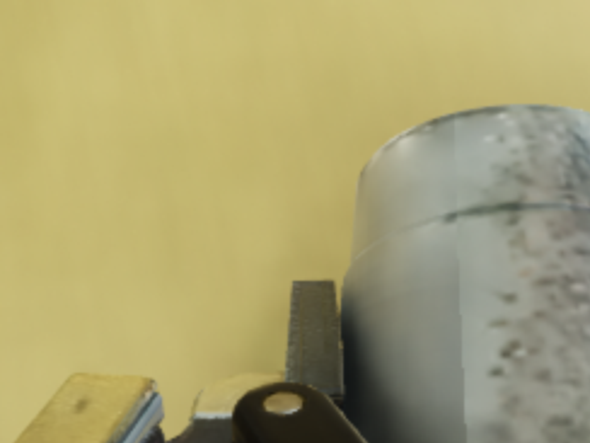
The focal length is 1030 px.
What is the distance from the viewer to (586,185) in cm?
14.0

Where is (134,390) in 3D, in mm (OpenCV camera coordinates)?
(-17, 18, 113)

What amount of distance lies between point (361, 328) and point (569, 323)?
0.030 meters

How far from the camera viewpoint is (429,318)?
0.438 ft

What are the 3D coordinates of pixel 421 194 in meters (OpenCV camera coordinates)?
(0.018, -0.004, 0.145)

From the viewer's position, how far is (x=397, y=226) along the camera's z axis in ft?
0.478

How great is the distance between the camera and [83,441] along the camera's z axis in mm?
104

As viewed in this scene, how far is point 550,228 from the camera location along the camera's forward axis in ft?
0.440

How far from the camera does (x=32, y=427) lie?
10.5 cm

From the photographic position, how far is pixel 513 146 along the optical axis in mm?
142

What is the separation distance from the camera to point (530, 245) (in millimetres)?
133

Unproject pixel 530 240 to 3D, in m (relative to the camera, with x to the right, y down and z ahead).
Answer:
(0.031, 0.002, 0.133)

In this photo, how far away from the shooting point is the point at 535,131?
143 mm
